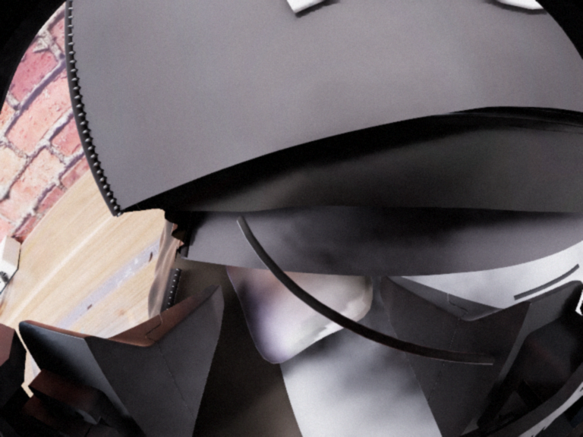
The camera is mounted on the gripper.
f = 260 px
Query: Is it the case that the spot at pixel [95, 183] is closer to the camera than the spot at pixel [279, 260]?
Result: No.
Query: Is the spot at pixel [353, 209] less than 7 cm out from the lens?
Result: No.
Query: Give the depth of the spot at pixel [486, 215] relative to the camera. Give it in centimeters.
Result: ~8.2 cm.
Query: How far away from the viewer does the spot at pixel [215, 16] sit (centimeters)?
Result: ~3.8 cm.
Query: Say the depth of the spot at pixel [156, 225]. Give it in centimeters.
Result: ~26.4 cm.
Query: Where along the depth axis is the spot at pixel [134, 213], counting from the camera (centimeters)?
Result: ~28.3 cm.
Query: How much distance lies between the spot at pixel [215, 16] and the spot at pixel [134, 213], point to point (centimeters)?
Result: ~30.5 cm.
Query: Using depth, how far is the spot at pixel [486, 215] from the spot at pixel [95, 183] (centimeters)?
Result: ~47.9 cm.
